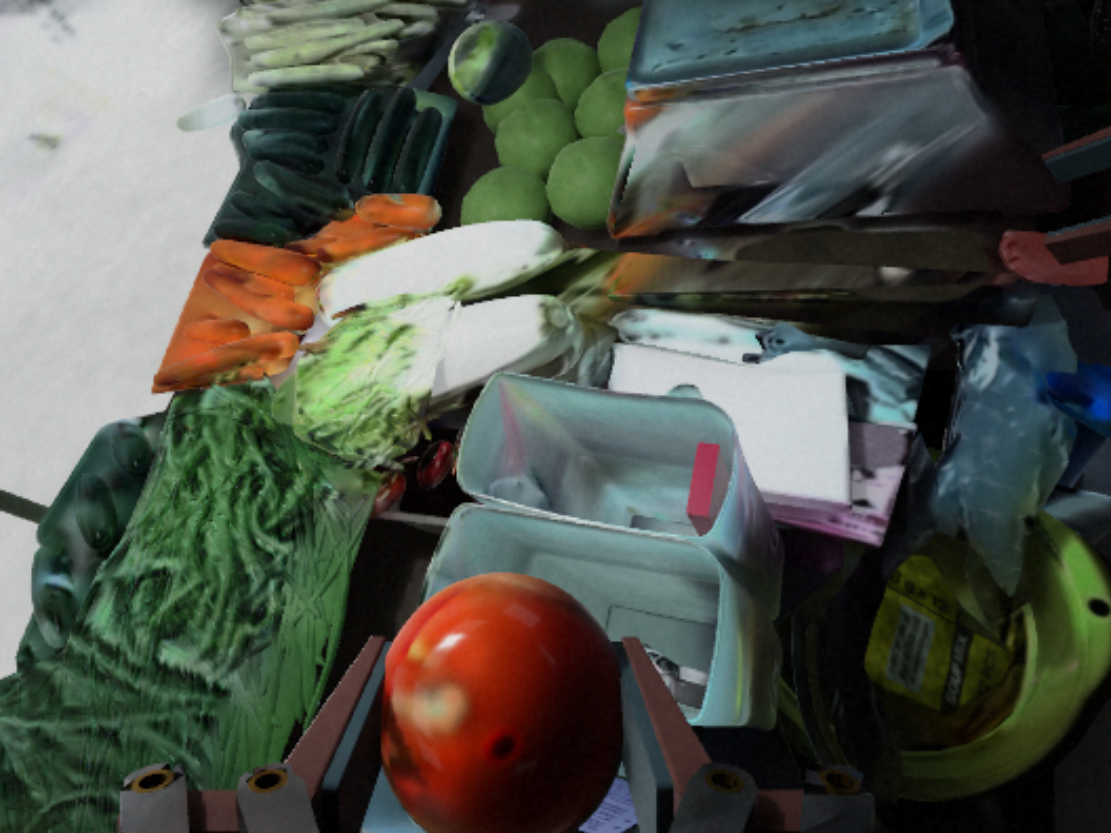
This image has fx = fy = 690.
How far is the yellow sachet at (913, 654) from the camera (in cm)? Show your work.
Real size: about 9.8 cm
Opposite edges: (871, 633), (986, 693)
Size in pixels = sqrt((986 - 871)^2 + (693 - 633)^2) = 130 px
Depth = focal length * real size / size in pixels = 690 * 9.8 / 130 = 52.0 cm
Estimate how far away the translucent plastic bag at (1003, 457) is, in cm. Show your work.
Real size: about 17.9 cm
Opposite edges: (990, 569), (1020, 328)
Size in pixels = sqrt((1020 - 990)^2 + (569 - 328)^2) = 243 px
Depth = focal length * real size / size in pixels = 690 * 17.9 / 243 = 50.8 cm
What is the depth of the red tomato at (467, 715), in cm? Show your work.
Real size: about 5.3 cm
Opposite edges: (381, 715), (622, 715)
Size in pixels = 622 - 381 = 241 px
Depth = focal length * real size / size in pixels = 690 * 5.3 / 241 = 15.2 cm
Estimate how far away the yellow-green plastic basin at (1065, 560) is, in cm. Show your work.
Real size: about 20.1 cm
Opposite edges: (962, 801), (1105, 557)
Size in pixels = sqrt((1105 - 962)^2 + (801 - 557)^2) = 283 px
Depth = focal length * real size / size in pixels = 690 * 20.1 / 283 = 49.0 cm
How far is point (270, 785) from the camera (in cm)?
11.1
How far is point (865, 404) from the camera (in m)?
0.543
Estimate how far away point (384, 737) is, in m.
0.153
